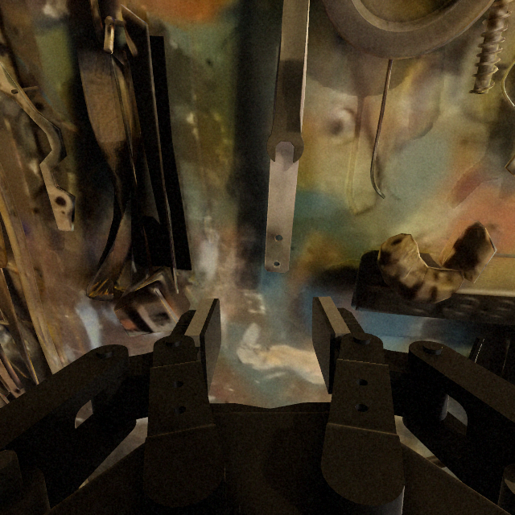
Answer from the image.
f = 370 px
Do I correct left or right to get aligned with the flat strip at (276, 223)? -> right
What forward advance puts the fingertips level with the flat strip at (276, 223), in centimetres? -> 16.2 cm
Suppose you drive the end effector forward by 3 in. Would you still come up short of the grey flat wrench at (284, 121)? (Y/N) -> Y
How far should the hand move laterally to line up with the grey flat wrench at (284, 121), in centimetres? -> 1.4 cm right
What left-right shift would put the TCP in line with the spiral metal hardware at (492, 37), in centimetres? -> 13.7 cm right
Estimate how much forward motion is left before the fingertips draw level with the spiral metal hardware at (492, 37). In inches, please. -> 4.3 in
